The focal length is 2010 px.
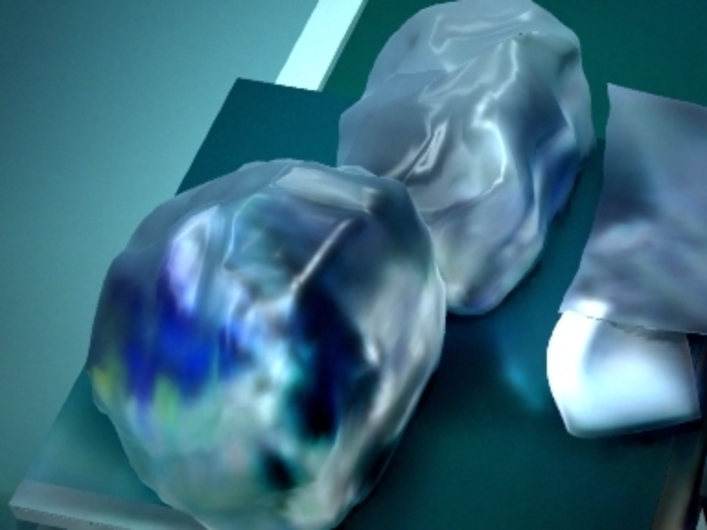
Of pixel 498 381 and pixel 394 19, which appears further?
pixel 394 19

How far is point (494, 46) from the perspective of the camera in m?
1.258

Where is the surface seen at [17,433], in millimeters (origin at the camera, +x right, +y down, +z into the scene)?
(-231, 116, 1387)

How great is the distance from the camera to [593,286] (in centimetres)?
118.3

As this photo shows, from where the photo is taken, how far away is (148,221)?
47.82 inches

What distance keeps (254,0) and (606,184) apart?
0.544 m

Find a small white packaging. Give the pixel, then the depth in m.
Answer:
(626, 396), 1.139 m

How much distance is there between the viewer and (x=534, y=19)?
4.266 ft

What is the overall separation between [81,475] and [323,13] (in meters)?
0.545

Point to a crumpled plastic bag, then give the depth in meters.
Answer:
(234, 339), 1.107 meters

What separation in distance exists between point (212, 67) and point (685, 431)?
642 millimetres

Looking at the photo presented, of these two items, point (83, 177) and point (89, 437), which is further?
point (83, 177)

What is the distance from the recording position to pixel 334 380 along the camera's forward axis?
1.129m

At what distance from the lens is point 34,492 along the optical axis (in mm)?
1251

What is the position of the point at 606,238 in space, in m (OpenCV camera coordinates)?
(0.152, -0.016, 1.206)

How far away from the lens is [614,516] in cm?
111.3

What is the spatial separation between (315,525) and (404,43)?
0.338 metres

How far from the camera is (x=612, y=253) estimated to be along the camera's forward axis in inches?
47.11

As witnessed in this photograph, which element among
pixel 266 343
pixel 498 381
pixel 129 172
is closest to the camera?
pixel 266 343
